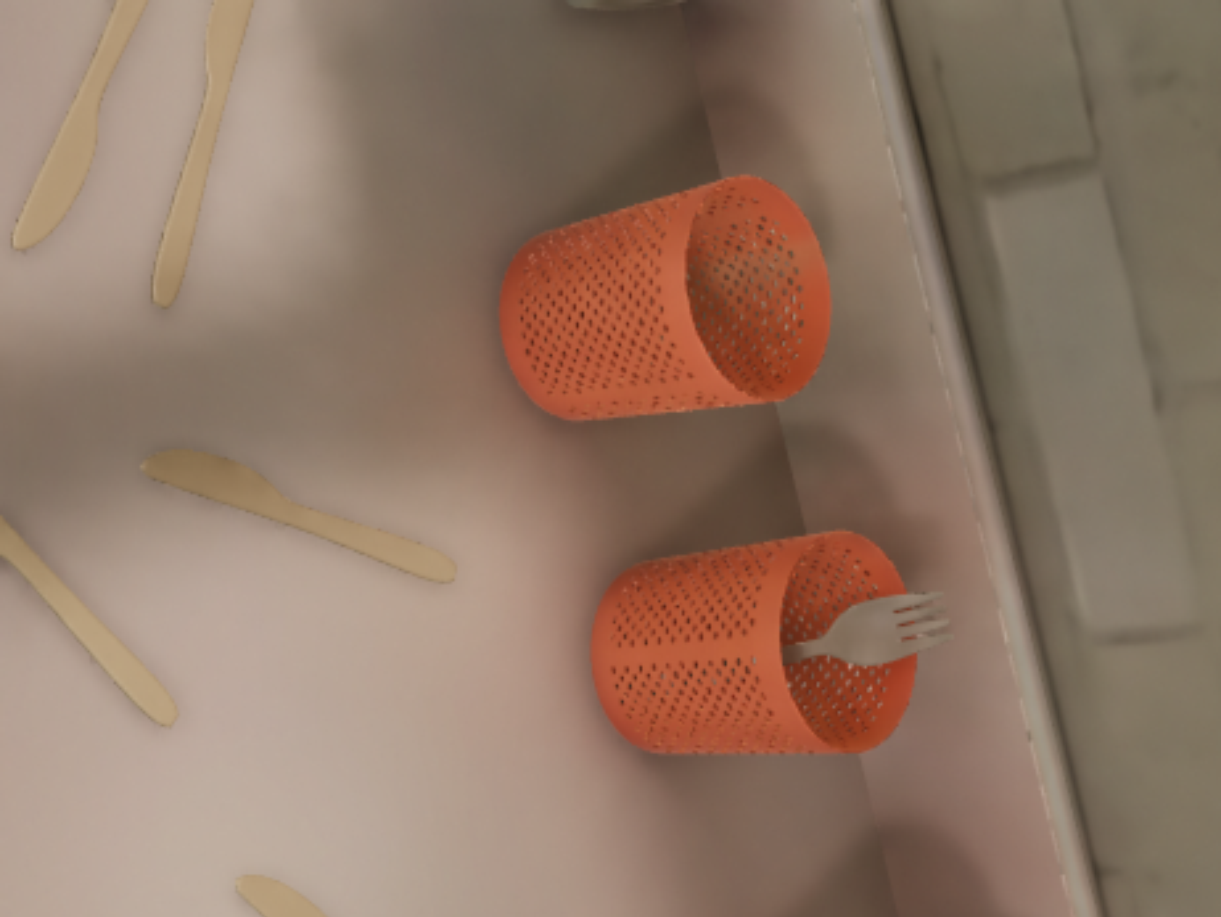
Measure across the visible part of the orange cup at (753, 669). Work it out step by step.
True size ≈ 8.7 cm
Opposite edges: (753, 544), (753, 753)
Apparent size = 753 − 544 = 209 px
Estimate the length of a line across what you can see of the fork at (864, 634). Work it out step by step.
True size ≈ 2.7 cm
Opposite edges: (856, 602), (872, 665)
Apparent size = √((872 − 856)² + (665 − 602)²) = 65 px
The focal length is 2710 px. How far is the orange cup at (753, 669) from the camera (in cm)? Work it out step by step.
Depth = focal length × true size / apparent size = 2710 × 8.7 / 209 = 112.8 cm
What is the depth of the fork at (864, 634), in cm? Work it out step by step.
Depth = focal length × true size / apparent size = 2710 × 2.7 / 65 = 112.6 cm
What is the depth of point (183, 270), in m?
1.01
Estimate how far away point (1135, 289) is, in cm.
115.4
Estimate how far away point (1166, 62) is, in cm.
111.7
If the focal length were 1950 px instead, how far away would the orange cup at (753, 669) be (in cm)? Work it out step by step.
Depth = focal length × true size / apparent size = 1950 × 8.7 / 209 = 81.2 cm
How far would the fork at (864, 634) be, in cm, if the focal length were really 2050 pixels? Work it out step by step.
Depth = focal length × true size / apparent size = 2050 × 2.7 / 65 = 85.2 cm
